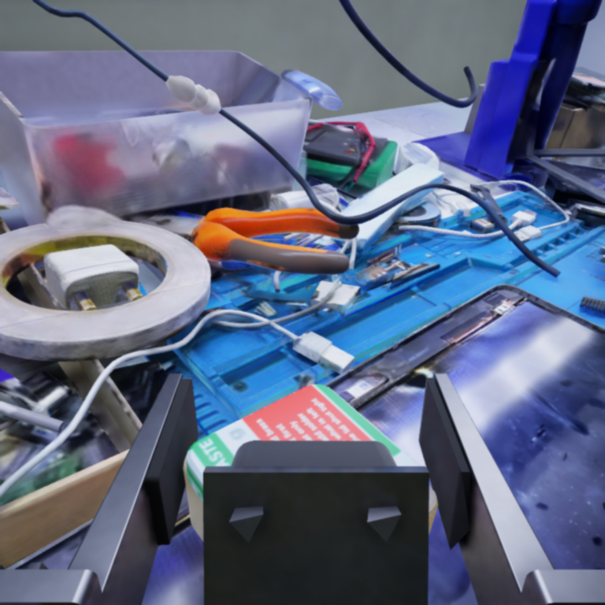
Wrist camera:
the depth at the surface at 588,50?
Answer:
About 98.4 centimeters.
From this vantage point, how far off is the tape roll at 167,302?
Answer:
About 24.9 centimeters.
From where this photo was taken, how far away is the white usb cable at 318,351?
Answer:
About 26.5 centimeters.
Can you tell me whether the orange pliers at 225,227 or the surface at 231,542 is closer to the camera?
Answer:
The surface at 231,542.
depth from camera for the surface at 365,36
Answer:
About 40.6 centimeters.
